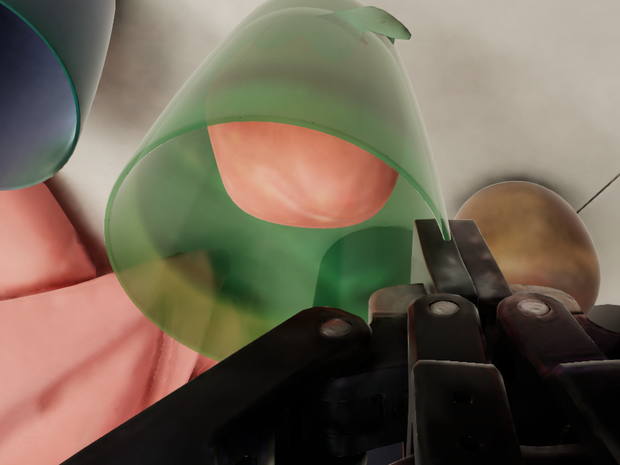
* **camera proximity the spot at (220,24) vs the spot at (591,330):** the spot at (591,330)
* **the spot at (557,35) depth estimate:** 29.0 centimetres
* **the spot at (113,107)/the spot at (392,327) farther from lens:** the spot at (113,107)
